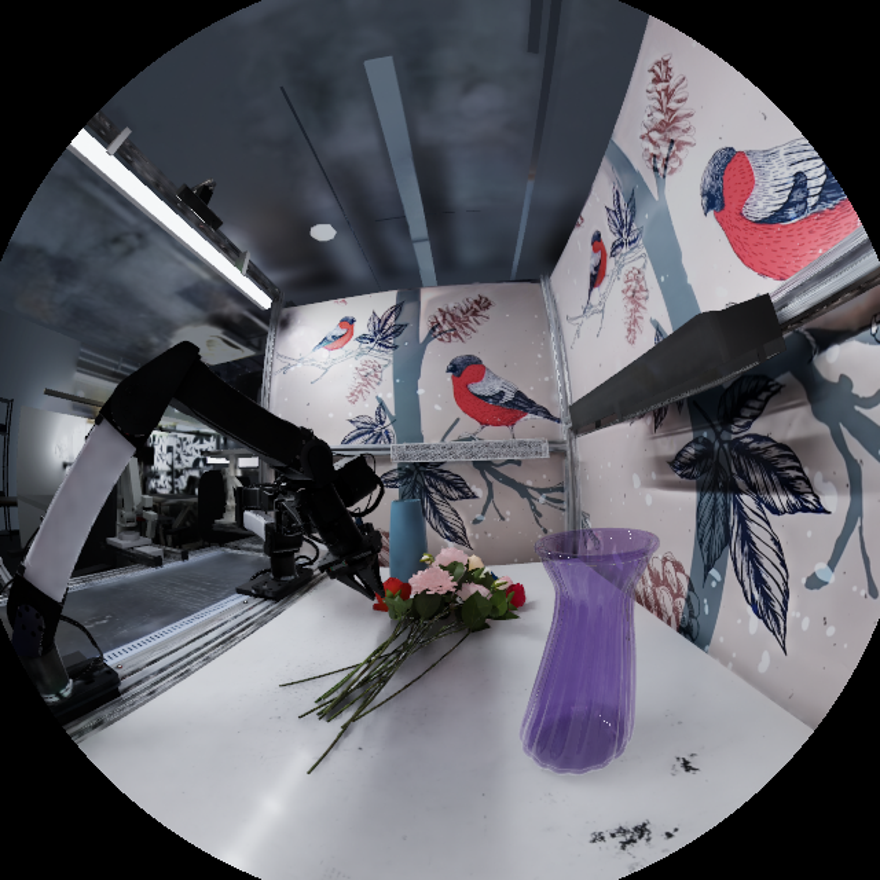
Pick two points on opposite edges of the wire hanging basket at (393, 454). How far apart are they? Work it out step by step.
Real size ≈ 45.3 cm
Opposite edges: (390, 453), (548, 448)
Size in pixels = √((548 - 390)² + (453 - 448)²) = 158 px
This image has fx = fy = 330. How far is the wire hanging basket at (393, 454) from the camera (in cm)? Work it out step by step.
Depth = focal length × real size / size in pixels = 330 × 45.3 / 158 = 94.6 cm
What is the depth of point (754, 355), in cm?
20.8
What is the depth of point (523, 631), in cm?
46.6
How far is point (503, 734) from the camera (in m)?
0.229
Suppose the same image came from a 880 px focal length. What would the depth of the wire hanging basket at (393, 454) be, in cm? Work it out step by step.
Depth = focal length × real size / size in pixels = 880 × 45.3 / 158 = 252.3 cm
